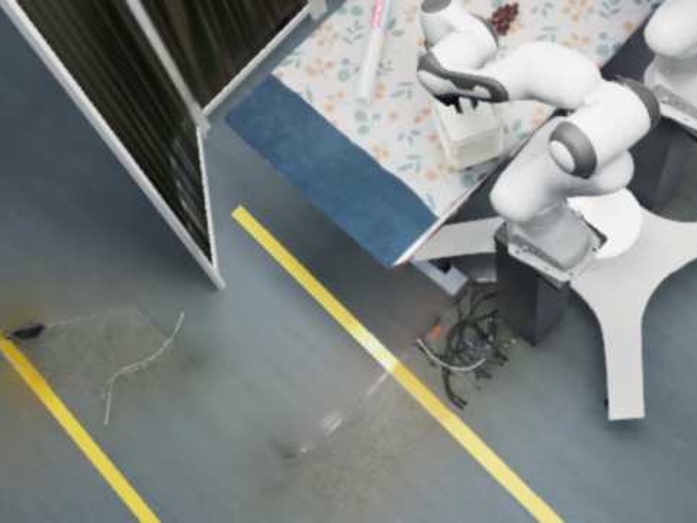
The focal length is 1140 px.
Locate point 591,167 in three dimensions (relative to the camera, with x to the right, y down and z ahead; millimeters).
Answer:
(433, -167, 2048)

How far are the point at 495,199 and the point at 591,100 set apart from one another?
37.1 centimetres

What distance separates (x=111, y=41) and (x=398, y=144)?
0.75 meters

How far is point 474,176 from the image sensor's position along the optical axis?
9.181ft

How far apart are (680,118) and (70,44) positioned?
142.6 centimetres

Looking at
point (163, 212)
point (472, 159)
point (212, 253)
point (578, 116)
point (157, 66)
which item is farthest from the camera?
point (212, 253)

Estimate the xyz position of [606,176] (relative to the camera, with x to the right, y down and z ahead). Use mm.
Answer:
(475, -157, 2119)

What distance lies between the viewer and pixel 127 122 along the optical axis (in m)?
2.76

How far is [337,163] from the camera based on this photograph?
2.86 metres

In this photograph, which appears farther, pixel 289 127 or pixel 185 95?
pixel 185 95

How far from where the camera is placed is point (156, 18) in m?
3.16

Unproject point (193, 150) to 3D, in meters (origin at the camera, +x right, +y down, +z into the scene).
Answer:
(-0.480, -0.345, 3.539)

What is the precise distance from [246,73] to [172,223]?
0.86 m

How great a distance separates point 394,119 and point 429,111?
90 millimetres

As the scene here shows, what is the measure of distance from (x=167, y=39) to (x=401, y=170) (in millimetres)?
888

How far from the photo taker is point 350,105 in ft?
9.54

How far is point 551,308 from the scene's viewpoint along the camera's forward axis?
315.6 cm

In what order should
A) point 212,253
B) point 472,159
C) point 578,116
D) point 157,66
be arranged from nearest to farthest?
point 578,116
point 472,159
point 157,66
point 212,253

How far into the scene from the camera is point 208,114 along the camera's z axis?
3695 millimetres

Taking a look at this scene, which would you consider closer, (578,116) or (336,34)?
(578,116)

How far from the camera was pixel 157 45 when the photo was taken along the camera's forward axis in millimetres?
3236

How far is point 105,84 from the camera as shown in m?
2.63

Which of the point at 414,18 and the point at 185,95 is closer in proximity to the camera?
the point at 414,18
